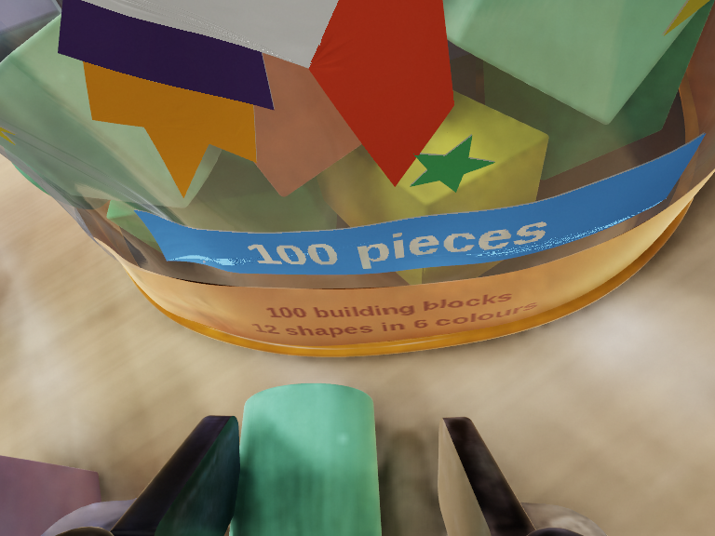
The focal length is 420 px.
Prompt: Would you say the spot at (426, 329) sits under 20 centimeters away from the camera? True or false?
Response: True.

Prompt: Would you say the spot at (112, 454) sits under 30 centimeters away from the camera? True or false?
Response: True.

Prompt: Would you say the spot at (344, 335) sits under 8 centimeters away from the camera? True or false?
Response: False.

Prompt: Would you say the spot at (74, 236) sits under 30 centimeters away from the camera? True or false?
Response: True.

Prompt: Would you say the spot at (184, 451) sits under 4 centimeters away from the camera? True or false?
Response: False.

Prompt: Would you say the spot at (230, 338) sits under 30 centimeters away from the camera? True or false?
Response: True.

